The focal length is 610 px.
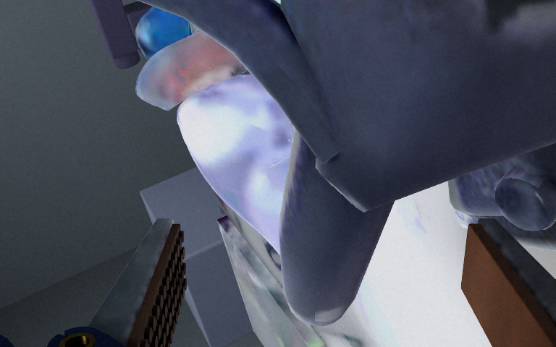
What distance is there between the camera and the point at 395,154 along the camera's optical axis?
0.399ft

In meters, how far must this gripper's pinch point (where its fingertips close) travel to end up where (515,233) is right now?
0.11

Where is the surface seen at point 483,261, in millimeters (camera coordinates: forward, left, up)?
(151, -51, -22)

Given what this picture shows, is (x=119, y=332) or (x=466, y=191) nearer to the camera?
(x=119, y=332)

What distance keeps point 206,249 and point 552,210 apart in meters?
1.68

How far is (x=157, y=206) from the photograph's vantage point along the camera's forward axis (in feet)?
6.72

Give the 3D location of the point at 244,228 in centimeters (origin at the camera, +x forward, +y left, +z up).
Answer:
(106.5, 5.9, -9.7)

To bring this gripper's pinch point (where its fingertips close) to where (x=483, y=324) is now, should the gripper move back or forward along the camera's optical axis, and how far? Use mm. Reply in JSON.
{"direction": "back", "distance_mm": 28}

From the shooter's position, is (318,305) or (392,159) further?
(318,305)

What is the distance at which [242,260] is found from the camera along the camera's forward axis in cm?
107.6

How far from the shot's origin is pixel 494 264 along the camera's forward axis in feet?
0.47

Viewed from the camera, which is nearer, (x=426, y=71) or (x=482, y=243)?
(x=426, y=71)

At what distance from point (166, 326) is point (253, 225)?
1.788 ft

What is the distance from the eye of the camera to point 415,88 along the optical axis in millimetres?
107

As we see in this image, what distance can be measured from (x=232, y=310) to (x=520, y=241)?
5.820ft

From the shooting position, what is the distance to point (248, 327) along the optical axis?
202.5 centimetres

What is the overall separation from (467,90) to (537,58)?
0.044ft

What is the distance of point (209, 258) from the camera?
183.0 cm

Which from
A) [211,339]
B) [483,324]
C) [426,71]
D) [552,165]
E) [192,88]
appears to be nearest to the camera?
[426,71]

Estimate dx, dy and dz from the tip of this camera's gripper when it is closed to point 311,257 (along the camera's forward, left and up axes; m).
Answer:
(0.007, 0.003, -0.008)

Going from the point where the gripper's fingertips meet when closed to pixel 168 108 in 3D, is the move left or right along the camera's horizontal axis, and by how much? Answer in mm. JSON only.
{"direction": "left", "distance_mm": 136}

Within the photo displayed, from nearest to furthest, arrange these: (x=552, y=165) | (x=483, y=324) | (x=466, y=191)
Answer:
(x=483, y=324)
(x=552, y=165)
(x=466, y=191)

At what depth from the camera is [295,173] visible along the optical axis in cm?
16.2

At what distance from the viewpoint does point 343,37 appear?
0.352 feet

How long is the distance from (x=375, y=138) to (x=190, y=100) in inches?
20.39

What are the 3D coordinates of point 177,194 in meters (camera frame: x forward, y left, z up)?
(2.088, 0.345, -0.071)
